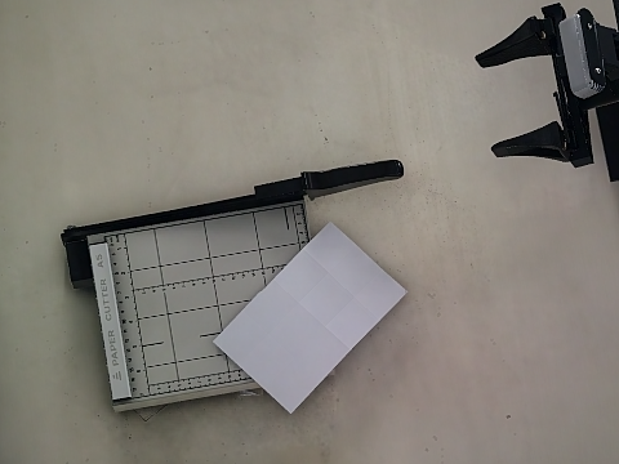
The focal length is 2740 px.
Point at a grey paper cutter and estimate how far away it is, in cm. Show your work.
Pixel: (170, 293)
Opposite edges: (182, 213), (213, 395)
Apparent size = √((213 - 182)² + (395 - 213)²) = 185 px
Actual size ≈ 18.8 cm
Depth = focal length · actual size / apparent size = 2740 · 18.8 / 185 = 278.4 cm
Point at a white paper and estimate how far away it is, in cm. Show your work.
Pixel: (337, 303)
Opposite edges: (251, 377), (367, 256)
Apparent size = √((367 - 251)² + (377 - 256)²) = 168 px
Actual size ≈ 17.0 cm
Depth = focal length · actual size / apparent size = 2740 · 17.0 / 168 = 277.3 cm
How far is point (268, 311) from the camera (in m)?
2.707
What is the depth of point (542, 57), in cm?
283.3
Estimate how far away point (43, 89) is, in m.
2.805
